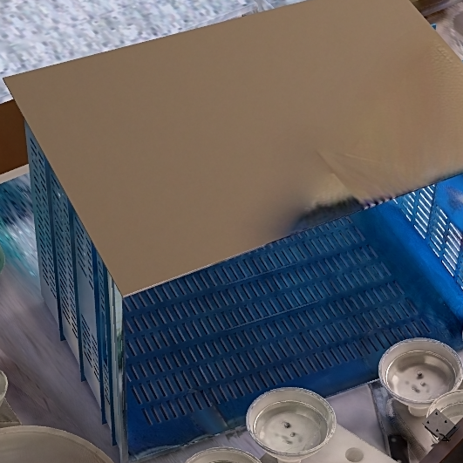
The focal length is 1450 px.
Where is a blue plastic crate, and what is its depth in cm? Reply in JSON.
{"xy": [221, 165], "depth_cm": 186.1}
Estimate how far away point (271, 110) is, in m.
1.937
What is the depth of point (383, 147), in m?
1.899
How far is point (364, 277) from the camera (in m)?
2.313
